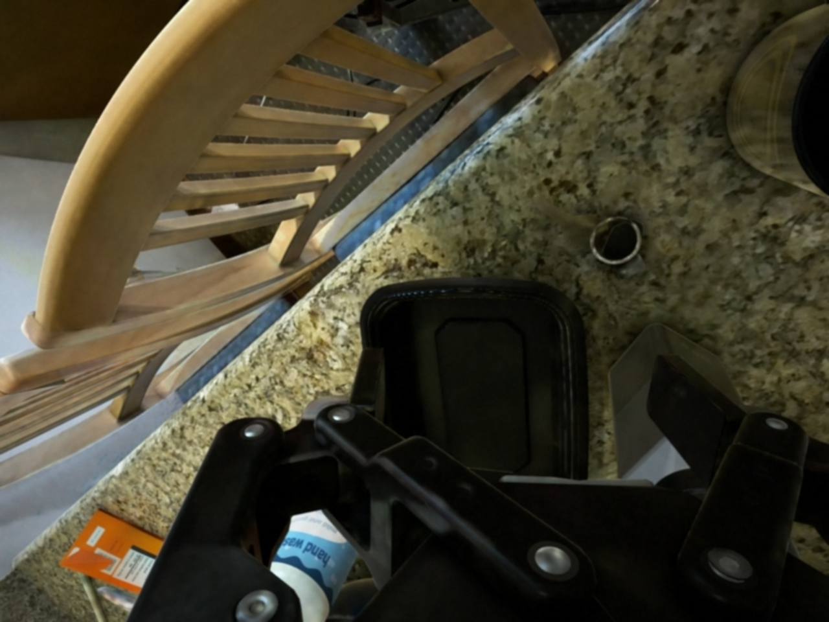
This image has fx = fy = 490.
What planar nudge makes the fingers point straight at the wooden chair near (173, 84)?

18.0 centimeters to the left / 10.0 centimeters up

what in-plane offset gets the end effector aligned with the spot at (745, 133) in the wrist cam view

12.7 centimeters to the right / 7.3 centimeters up

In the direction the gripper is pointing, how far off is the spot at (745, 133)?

10.2 centimeters

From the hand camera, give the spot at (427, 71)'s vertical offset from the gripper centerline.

12.9 centimeters up

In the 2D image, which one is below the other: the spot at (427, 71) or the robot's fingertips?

the robot's fingertips

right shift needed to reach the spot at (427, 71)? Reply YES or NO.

NO

